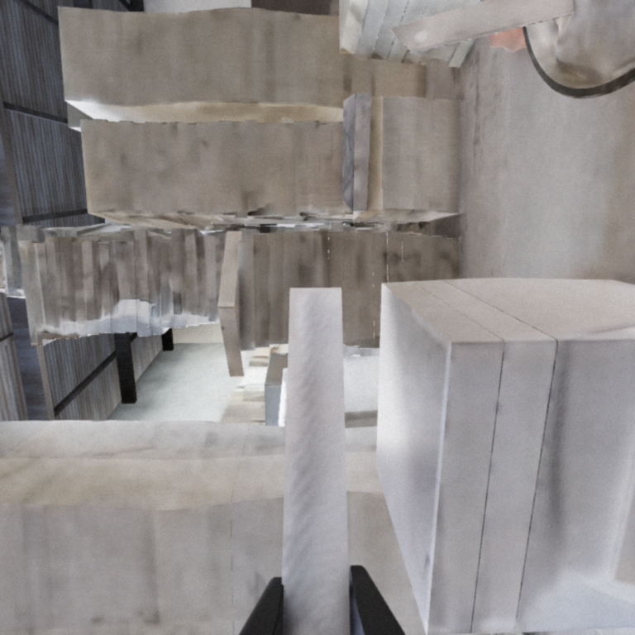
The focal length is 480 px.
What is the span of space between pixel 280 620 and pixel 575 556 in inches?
4.14

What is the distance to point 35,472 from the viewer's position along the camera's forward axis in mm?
419

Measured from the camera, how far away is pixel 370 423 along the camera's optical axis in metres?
0.581

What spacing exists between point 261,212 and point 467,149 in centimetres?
24.3

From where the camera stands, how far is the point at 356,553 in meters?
0.382

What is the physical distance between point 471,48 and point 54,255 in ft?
1.585

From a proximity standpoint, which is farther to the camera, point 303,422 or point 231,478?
point 231,478

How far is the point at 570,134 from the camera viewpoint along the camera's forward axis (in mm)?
269

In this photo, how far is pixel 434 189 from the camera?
45.0 centimetres

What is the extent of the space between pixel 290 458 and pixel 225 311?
31.1cm

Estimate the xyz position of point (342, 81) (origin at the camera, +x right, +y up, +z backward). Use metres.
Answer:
(0.029, 0.274, -0.562)

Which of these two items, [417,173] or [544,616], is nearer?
[544,616]

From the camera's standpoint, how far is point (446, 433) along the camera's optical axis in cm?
13.8

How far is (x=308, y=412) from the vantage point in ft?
0.405

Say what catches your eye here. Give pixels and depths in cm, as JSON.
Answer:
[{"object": "white tile", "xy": [305, 521], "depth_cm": 11.2}]

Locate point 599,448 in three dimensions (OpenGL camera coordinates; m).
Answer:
(0.082, -0.038, -0.141)

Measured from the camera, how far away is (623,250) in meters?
0.228

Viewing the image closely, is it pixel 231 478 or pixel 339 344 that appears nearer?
pixel 339 344
